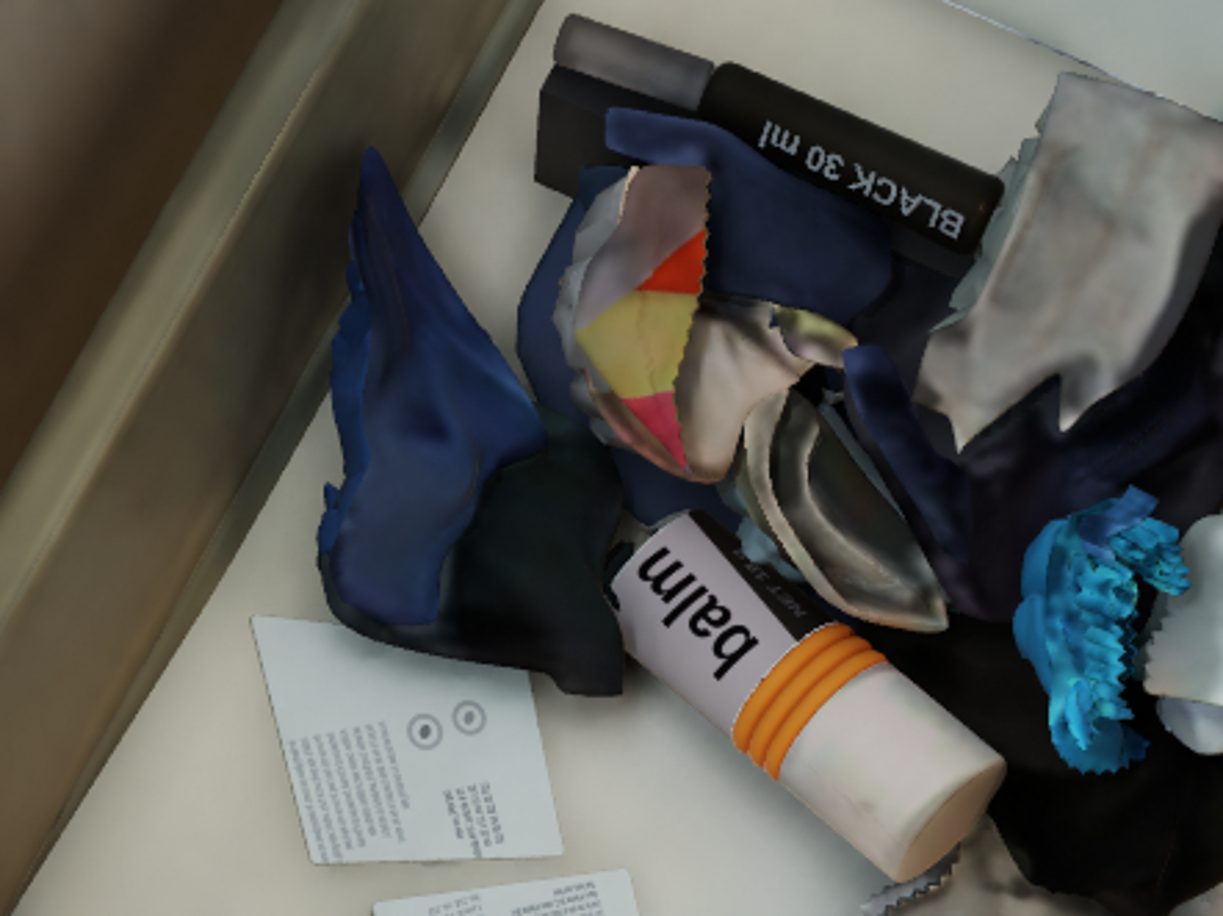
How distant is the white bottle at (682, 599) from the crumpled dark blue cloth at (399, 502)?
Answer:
60 mm
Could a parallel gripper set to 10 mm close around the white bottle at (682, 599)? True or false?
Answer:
False
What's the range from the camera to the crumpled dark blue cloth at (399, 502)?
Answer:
955 mm
